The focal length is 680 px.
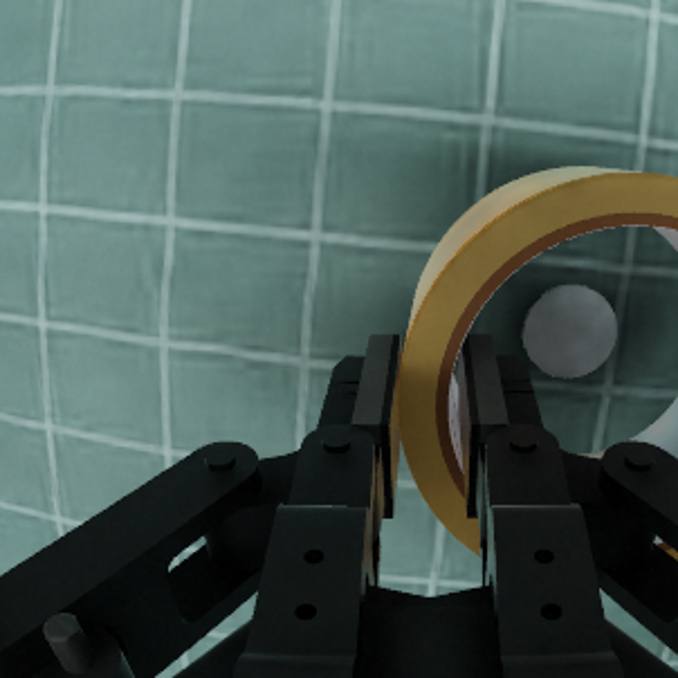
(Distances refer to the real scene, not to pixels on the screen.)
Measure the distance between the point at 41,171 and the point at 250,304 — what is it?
0.083 meters

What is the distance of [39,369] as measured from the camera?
0.225 meters

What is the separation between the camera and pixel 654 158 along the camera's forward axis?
18.0 centimetres

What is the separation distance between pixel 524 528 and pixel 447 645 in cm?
1.8

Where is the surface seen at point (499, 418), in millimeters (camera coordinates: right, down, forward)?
(27, 14, 116)

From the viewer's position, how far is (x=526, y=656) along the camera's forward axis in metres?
0.065

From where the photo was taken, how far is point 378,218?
0.643ft

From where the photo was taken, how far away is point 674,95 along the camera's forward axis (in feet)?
0.572

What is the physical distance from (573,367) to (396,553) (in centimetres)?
8.8

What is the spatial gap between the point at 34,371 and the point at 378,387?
0.495 ft

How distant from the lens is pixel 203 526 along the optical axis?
0.099 metres

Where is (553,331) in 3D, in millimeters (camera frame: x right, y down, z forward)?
(62, -2, 192)

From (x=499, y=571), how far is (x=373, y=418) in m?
0.045

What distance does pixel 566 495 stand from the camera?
9.5 centimetres

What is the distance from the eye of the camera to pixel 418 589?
229mm

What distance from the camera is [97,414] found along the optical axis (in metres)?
0.226

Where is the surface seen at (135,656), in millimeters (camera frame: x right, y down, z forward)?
(-31, 48, 93)
